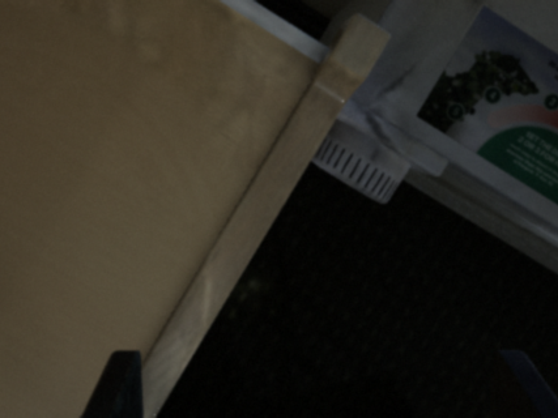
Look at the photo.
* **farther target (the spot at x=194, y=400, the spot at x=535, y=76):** the spot at x=194, y=400
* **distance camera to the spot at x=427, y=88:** 0.427m
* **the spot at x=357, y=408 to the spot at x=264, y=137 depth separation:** 0.762m
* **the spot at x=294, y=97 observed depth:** 0.337m
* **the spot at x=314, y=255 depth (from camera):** 1.064m
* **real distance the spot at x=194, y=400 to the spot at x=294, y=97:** 0.826m
